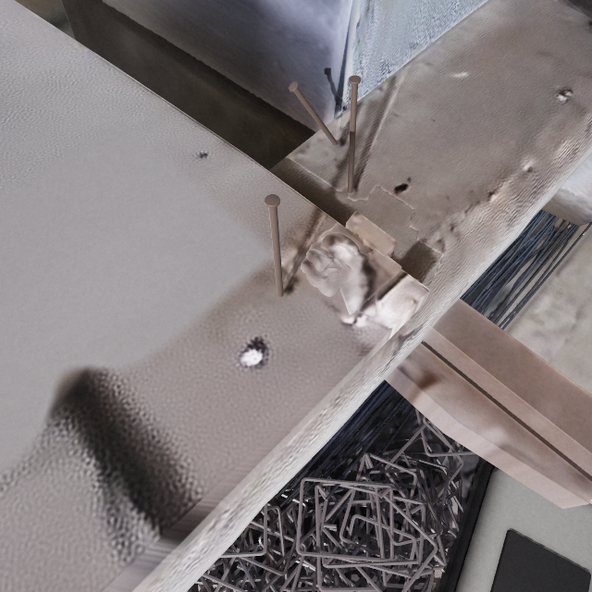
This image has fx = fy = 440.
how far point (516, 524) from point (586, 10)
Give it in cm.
Going straight from point (516, 524) to point (586, 10) covers 86.1 centimeters.

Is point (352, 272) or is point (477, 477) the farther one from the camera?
Comparing how far point (352, 272) and point (477, 477) are from the camera, the farther is point (477, 477).

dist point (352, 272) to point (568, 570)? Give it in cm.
The vector from point (352, 272) to point (568, 570) has a length of 92.2 centimeters.

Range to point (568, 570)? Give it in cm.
From the viewpoint of this photo, point (568, 570) is 79.1 centimeters away.

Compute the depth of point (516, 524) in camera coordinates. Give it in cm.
Judging by eye, point (516, 524) is 83.5 centimeters from the camera.

